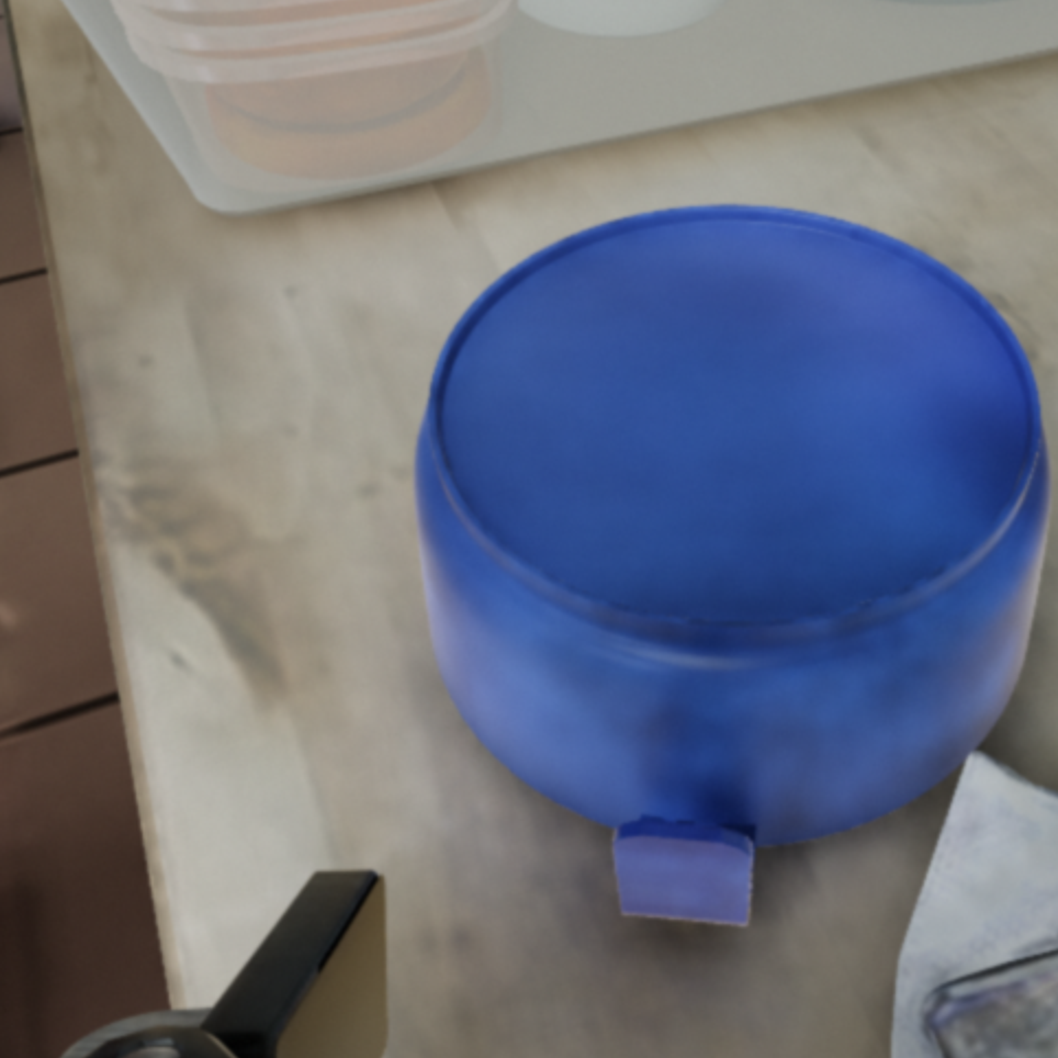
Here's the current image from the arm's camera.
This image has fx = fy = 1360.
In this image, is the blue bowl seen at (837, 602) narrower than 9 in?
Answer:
Yes.
